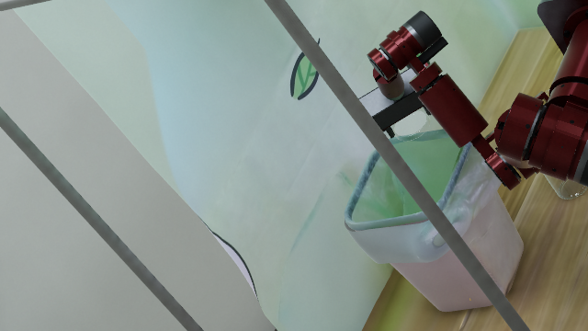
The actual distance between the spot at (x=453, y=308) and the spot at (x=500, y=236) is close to 17cm.
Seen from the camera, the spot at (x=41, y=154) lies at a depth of 266cm.
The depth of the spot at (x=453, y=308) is 304cm.
